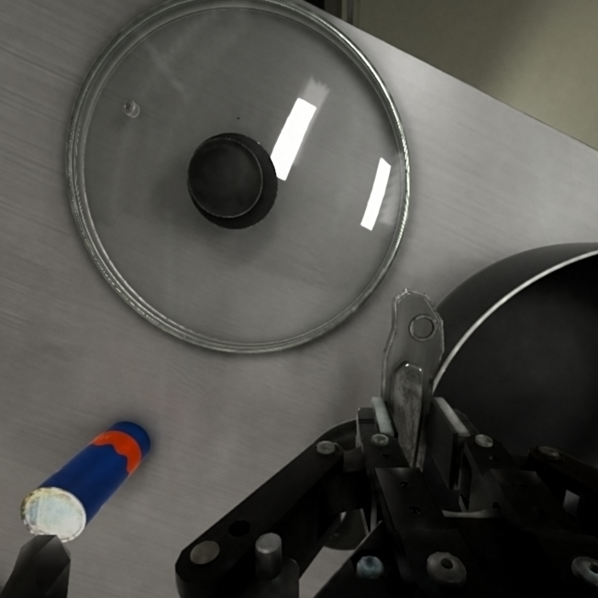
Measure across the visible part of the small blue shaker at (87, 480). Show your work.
Actual size: about 4.0 cm
Opposite edges: (69, 459), (106, 503)
Apparent size = sqrt((106 - 69)^2 + (503 - 459)^2) = 57 px
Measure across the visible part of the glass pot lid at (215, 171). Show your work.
Actual size: about 24.3 cm
Opposite edges: (66, 171), (410, 171)
Apparent size = 410 - 66 = 344 px
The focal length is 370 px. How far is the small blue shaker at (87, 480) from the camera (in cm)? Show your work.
Depth = focal length * actual size / apparent size = 370 * 4.0 / 57 = 26.0 cm
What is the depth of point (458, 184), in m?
0.276
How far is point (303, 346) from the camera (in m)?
0.301
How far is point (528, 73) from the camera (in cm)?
108.2
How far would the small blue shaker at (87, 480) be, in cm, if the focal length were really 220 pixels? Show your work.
Depth = focal length * actual size / apparent size = 220 * 4.0 / 57 = 15.4 cm
